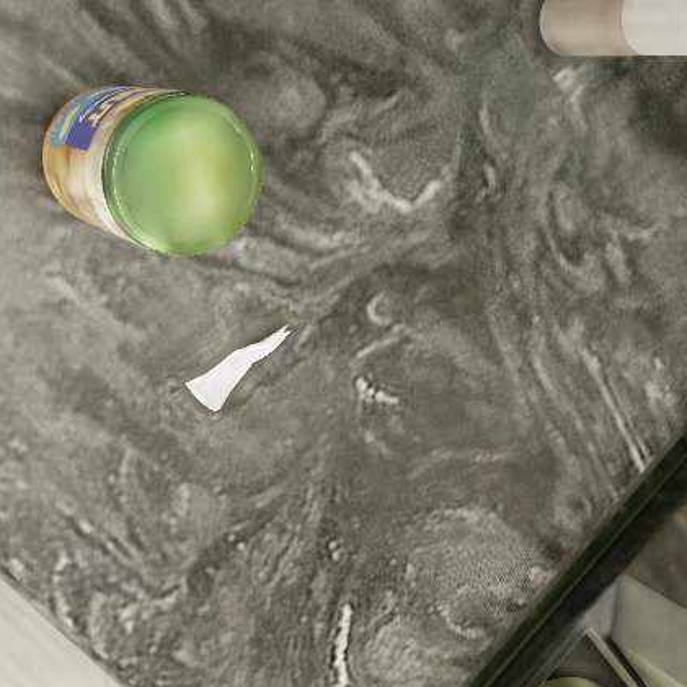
[request] Give me the range from the camera to the squeeze bottle at (627, 15). Tell me briefly.
[reply] Close to 657 millimeters.
[request] Camera distance of the white scrap at (227, 369)? Tell me briefly.
[reply] Around 674 millimeters.
[request] Tell me the distance from the camera to the spot at (188, 439). Tell me briefly.
[reply] 673 millimeters from the camera.
[request] Figure out whether the spot at (330, 141) or the spot at (523, 557) is nearer the camera. Tell me briefly.
[reply] The spot at (330, 141) is closer to the camera.
[request] Which one's nearer, the spot at (389, 434) or the spot at (5, 488)? Tell me briefly.
[reply] That's the spot at (5, 488).
